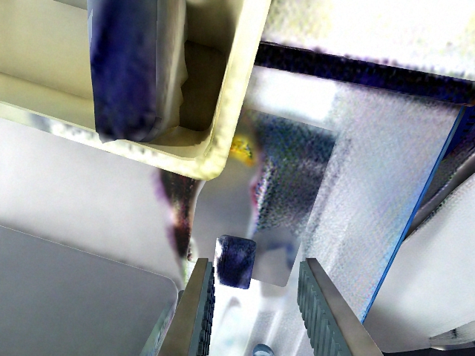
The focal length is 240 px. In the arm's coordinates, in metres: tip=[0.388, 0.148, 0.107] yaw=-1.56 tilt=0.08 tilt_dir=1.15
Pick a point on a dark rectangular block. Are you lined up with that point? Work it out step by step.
Dark rectangular block: pixel (240, 262)
Spot straight below the gripper: (256, 229)
Error right in the picture ≈ -0.010 m
Error up in the picture ≈ -0.022 m
Picture right, in the arm's axes = (cos(yaw), sin(yaw)) = (cos(-1.56), sin(-1.56)) = (0.011, -1.000)
Picture up, in the arm's axes = (-sin(yaw), cos(yaw)) = (1.000, 0.011)
Move = error right * picture right + error up * picture up = -0.010 * (0.011, -1.000) + (-0.022) * (1.000, 0.011) = (-0.022, 0.010) m
New position = tip + move = (0.388, 0.148) + (-0.022, 0.010) = (0.366, 0.158) m
Length of the move = sqrt((-0.022)^2 + 0.010^2) = 0.024 m
Lined up (within 0.02 m)? 0.024 >= 0.02, so no
